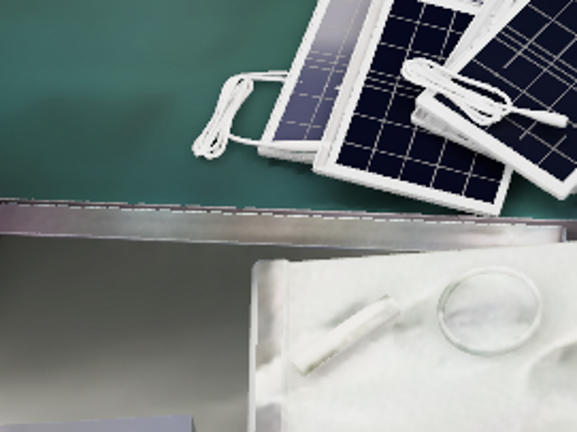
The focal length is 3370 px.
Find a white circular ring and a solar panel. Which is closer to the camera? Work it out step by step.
White circular ring: at (505, 305), depth ≈ 263.9 cm
Solar panel: at (418, 162), depth ≈ 292.3 cm
Compare the depths: 263.9 < 292.3
Answer: white circular ring
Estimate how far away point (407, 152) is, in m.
2.928
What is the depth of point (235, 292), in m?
2.878
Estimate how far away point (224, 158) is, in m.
2.967
